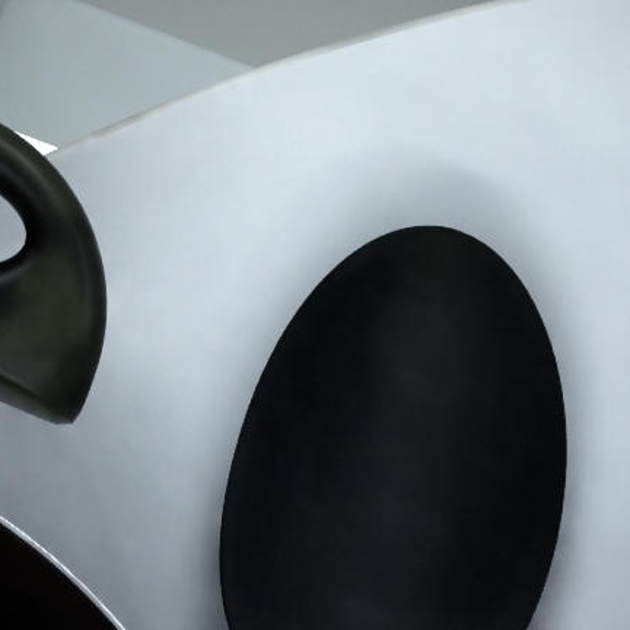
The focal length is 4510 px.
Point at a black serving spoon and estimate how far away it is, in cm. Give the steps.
Location: (360, 400)
Edge pixels: (240, 428), (565, 428)
Size in the image = 565 - 240 = 325 px
Physical size: about 7.0 cm
Depth = focal length * physical size / size in the image = 4510 * 7.0 / 325 = 97.1 cm
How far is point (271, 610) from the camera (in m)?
0.97
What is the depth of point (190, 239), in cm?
100.5
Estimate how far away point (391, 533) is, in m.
0.98
